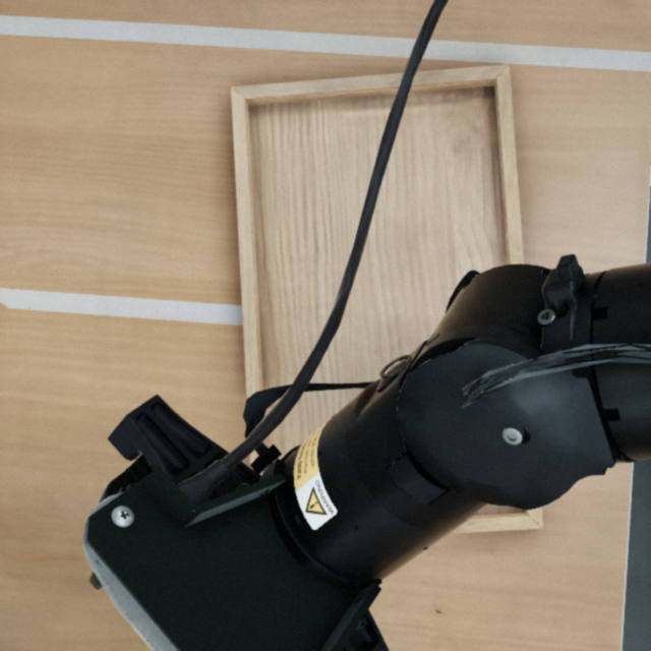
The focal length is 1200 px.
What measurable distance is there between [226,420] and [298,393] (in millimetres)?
243

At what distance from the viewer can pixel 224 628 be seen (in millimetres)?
393

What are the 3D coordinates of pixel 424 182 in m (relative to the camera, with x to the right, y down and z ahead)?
(0.057, -0.082, 0.685)

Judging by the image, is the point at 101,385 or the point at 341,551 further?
the point at 101,385

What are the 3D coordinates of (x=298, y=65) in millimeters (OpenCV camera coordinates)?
(-16, -153, 705)

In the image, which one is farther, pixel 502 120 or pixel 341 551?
pixel 502 120

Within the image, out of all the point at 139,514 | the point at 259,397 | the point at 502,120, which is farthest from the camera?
the point at 502,120

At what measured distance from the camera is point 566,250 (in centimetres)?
68.9

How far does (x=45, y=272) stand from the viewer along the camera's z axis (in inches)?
27.74

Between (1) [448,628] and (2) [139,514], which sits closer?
(2) [139,514]

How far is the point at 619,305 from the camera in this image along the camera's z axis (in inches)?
13.22

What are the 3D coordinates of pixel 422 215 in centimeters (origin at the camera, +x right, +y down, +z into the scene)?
(5.5, -6.3, 68.4)

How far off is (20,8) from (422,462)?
1.529 ft

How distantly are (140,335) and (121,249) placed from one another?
0.05 m

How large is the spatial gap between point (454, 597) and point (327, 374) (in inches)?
5.71

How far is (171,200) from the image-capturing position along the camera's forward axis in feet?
2.31

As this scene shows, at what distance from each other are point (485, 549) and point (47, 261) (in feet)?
1.00

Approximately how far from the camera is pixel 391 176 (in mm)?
687

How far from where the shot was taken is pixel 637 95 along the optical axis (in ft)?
2.27

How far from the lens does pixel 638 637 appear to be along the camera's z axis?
4.569ft

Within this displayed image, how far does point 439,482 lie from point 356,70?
14.90 inches

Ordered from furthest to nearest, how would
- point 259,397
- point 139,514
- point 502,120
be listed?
point 502,120
point 259,397
point 139,514

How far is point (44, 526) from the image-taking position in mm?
695
